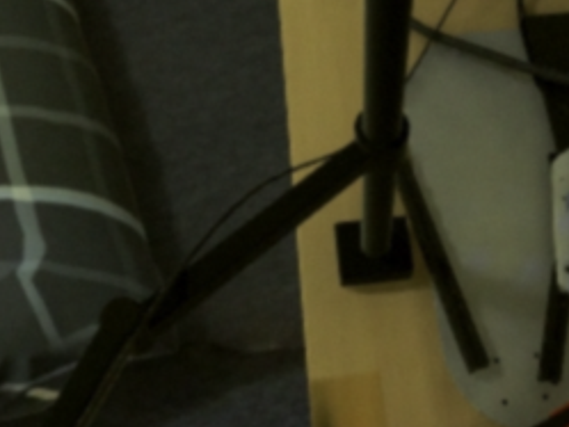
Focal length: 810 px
**Question:** Camera distance of the point at (519, 147)? Answer in m. Tell me briefly.
**Answer:** 0.872 meters from the camera.

**Question:** what depth is the point at (380, 60) at
Answer in m. Tell me briefly.
**Answer:** Estimated at 0.496 meters.

**Question:** Compute the depth of the point at (90, 224) in camera coordinates. Answer in m. Tell me briefly.
**Answer:** Close to 1.558 meters.

**Question:** Which of these two is further from the camera: the point at (519, 115), the point at (538, 403)? Tell me briefly.
**Answer:** The point at (519, 115) is further.

**Question:** How far is the point at (394, 33) from where the picture was taken? Answer in m. Tell me briefly.
**Answer:** That's 0.469 meters.

**Question:** What's the camera depth reading for the point at (83, 117)? Answer in m. Tell me briefly.
**Answer:** About 1.677 meters.

**Question:** Please determine how far apart the point at (90, 224) and the point at (519, 115) are. Answer in m. Tell me briefly.
**Answer:** Approximately 0.915 meters.

